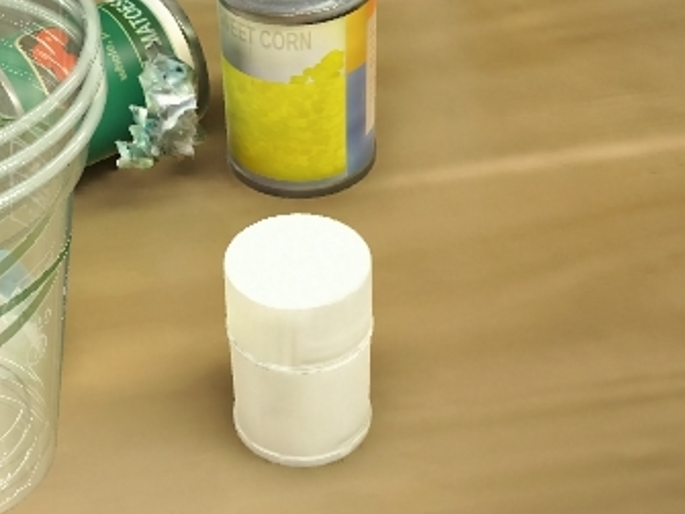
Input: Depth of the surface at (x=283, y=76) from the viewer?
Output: Looks like 0.461 m.
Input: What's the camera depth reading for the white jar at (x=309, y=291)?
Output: Roughly 0.375 m.
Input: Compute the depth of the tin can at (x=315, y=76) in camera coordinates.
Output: Somewhere near 0.462 m.
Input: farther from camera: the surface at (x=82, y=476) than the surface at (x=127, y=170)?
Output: no
